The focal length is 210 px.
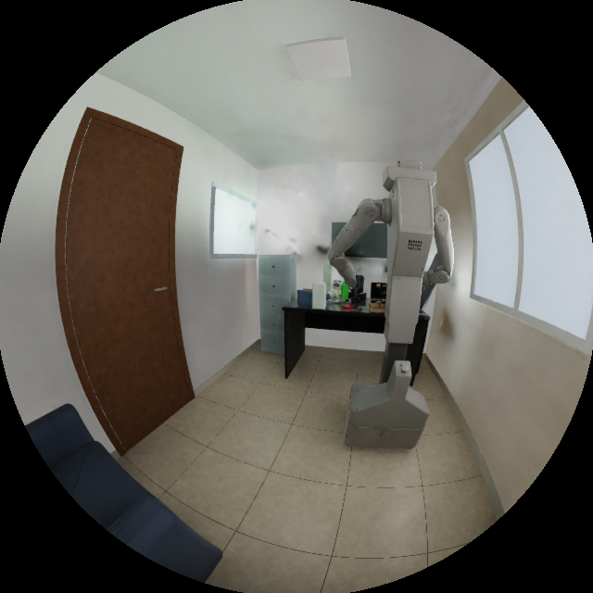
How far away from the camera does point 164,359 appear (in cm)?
124.8

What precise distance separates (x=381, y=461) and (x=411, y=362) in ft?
3.50

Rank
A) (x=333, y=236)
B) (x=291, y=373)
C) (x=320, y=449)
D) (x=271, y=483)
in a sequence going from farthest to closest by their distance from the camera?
1. (x=333, y=236)
2. (x=291, y=373)
3. (x=320, y=449)
4. (x=271, y=483)

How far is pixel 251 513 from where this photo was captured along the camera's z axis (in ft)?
1.98

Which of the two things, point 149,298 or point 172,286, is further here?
point 172,286

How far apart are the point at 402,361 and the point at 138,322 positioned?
157.0 cm

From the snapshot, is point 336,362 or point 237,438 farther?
point 336,362

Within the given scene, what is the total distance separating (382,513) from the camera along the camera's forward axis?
0.56 metres

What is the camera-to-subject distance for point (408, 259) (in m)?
0.94

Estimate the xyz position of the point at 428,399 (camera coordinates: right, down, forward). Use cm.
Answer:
(119.3, 93.3, 144.8)

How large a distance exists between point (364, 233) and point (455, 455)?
2224 mm

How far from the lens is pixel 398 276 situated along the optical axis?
1.03 meters

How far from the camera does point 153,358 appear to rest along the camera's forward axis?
1.15m

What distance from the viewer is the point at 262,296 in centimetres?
245.5

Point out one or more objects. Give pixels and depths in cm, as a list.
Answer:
- white storage container (316, 285): 170.4 cm

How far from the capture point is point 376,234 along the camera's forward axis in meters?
2.10

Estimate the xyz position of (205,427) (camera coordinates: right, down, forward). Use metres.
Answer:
(-0.670, 0.963, 1.211)

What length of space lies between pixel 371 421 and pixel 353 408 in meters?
0.13
